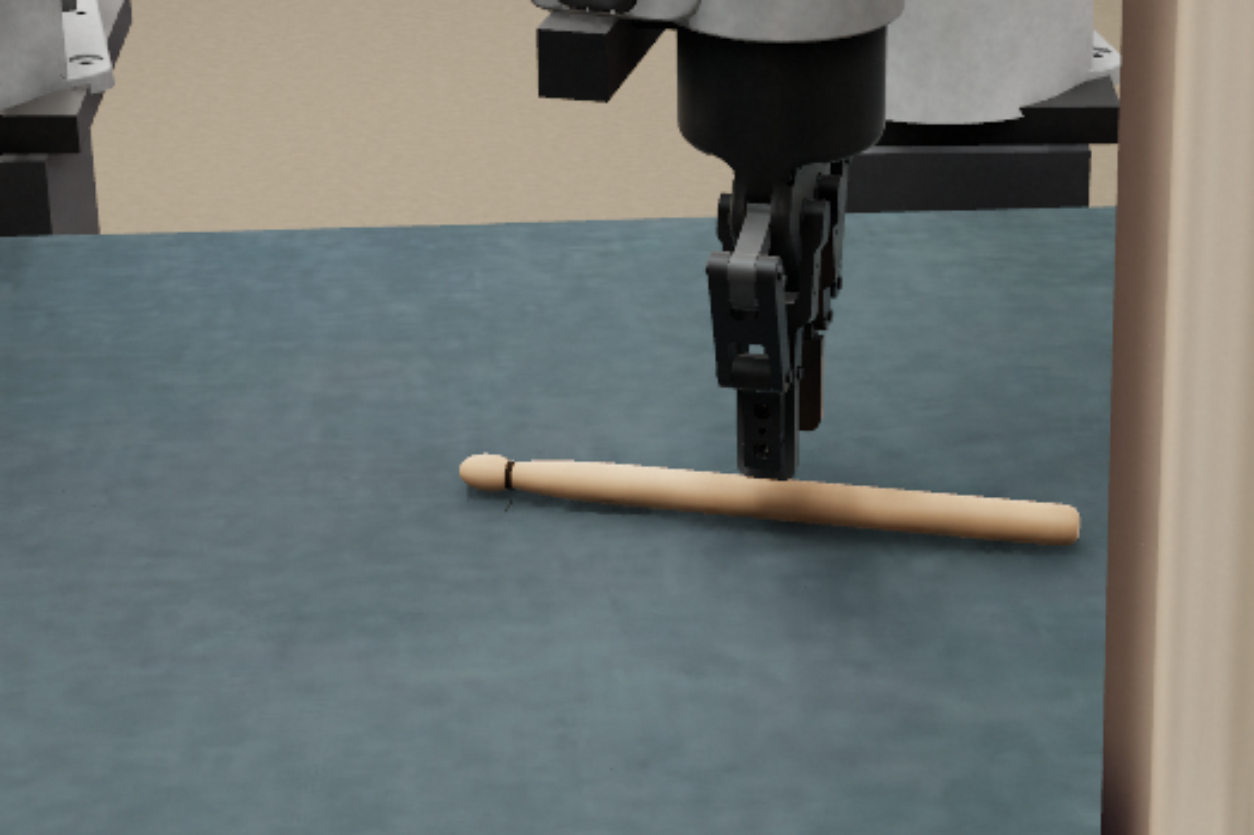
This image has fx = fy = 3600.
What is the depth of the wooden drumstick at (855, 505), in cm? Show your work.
Physical size: about 23.9 cm
Endpoints: (459, 470), (1078, 526)
Apparent size = sqrt((1078 - 459)^2 + (526 - 470)^2) = 622 px
Distance = focal length * physical size / apparent size = 3600 * 23.9 / 622 = 138.3 cm
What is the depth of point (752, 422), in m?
1.32
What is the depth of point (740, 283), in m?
1.26
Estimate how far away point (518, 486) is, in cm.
137.9
